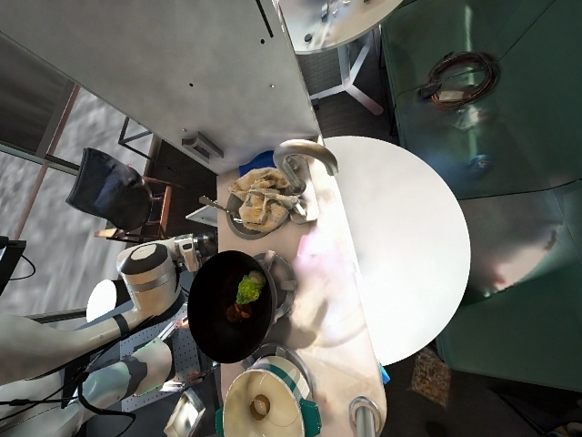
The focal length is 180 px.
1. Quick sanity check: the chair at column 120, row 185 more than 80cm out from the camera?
Yes
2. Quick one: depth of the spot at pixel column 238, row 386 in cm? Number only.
29.2
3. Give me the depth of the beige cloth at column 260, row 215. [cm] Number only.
38.8
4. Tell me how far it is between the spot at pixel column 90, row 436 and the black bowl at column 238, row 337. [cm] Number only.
122.5
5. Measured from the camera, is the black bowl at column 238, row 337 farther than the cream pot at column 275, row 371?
Yes
